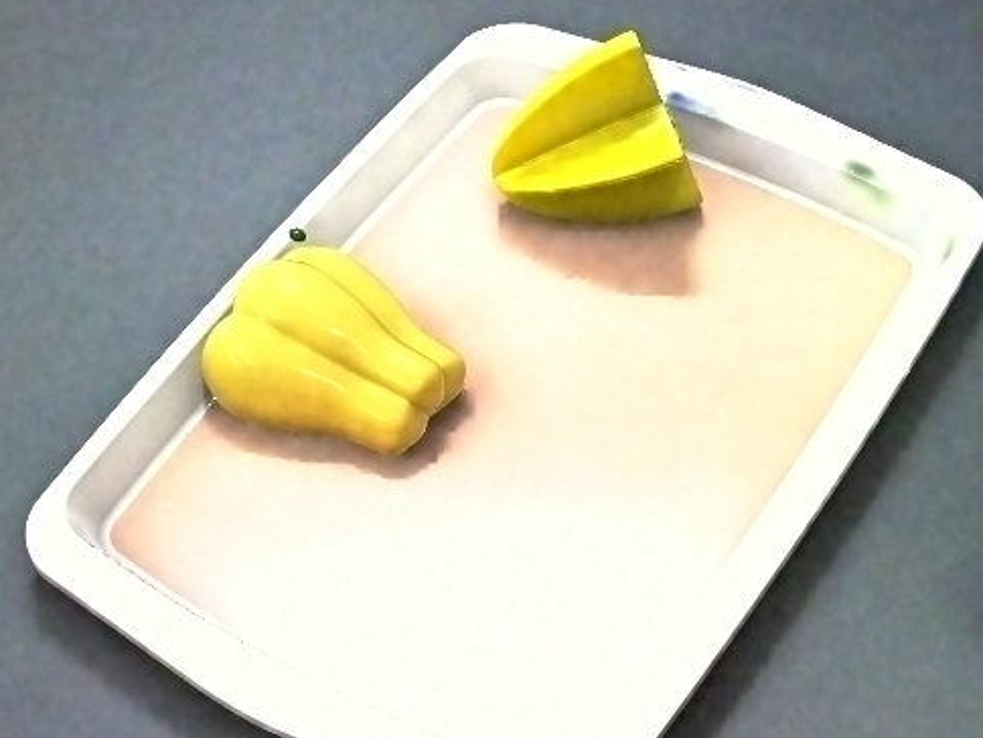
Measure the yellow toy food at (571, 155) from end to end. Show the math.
Actual size ~ 4.7 cm
Edge pixels: (498, 186), (670, 115)
Size in pixels = sqrt((670 - 498)**2 + (186 - 115)**2) = 186 px
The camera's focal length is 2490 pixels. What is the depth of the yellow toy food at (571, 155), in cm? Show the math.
Depth = focal length * actual size / size in pixels = 2490 * 4.7 / 186 = 62.9 cm
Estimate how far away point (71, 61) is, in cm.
70.1
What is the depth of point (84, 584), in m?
0.55
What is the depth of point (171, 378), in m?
0.59
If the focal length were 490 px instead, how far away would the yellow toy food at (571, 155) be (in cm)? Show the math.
Depth = focal length * actual size / size in pixels = 490 * 4.7 / 186 = 12.4 cm
